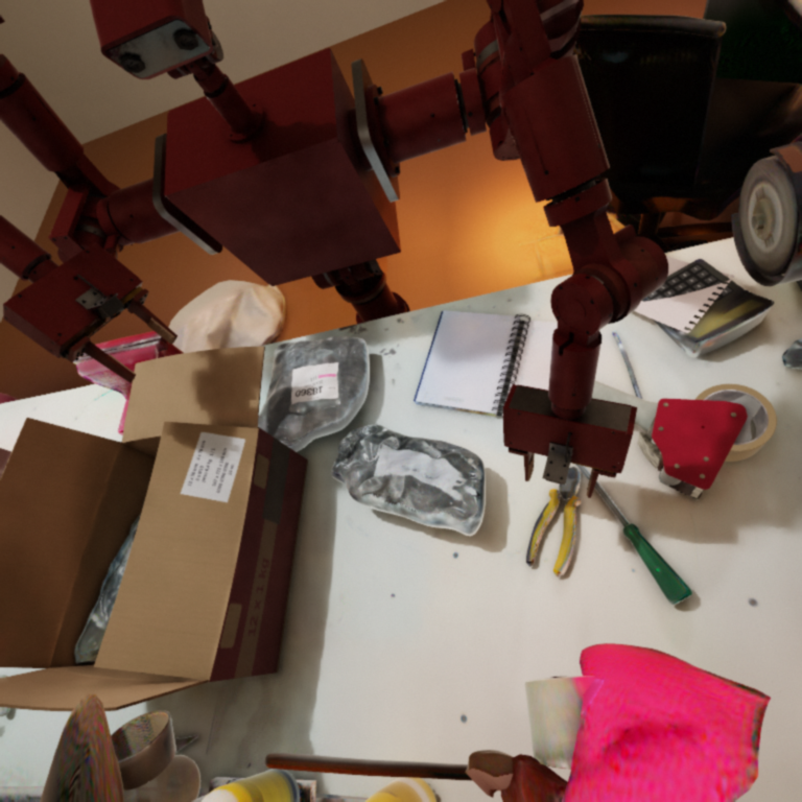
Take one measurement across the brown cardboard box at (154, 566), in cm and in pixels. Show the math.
Physical size: about 52.5 cm
Endpoints: (154, 359), (154, 698)
Apparent size = 698 - 359 = 339 px
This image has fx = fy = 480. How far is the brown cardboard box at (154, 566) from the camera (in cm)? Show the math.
Distance from the camera = focal length * physical size / apparent size = 480 * 52.5 / 339 = 74.3 cm
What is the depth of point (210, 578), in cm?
64.6
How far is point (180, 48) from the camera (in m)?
0.535
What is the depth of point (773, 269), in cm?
65.7
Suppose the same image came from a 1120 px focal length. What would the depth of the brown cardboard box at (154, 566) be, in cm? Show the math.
Distance from the camera = focal length * physical size / apparent size = 1120 * 52.5 / 339 = 173.5 cm
